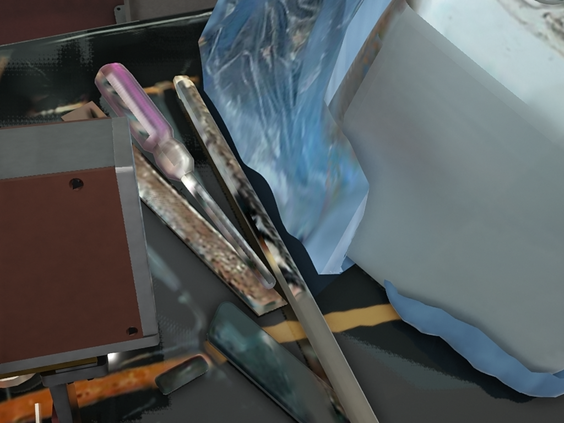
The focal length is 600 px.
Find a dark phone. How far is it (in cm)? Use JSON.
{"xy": [282, 385], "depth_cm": 36.6}
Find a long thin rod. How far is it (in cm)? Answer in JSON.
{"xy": [341, 368], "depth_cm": 36.1}
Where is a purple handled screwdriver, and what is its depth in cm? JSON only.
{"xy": [173, 153], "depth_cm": 40.2}
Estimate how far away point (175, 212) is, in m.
0.41
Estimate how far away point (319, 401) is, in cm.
36.6
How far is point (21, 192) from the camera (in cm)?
19.2
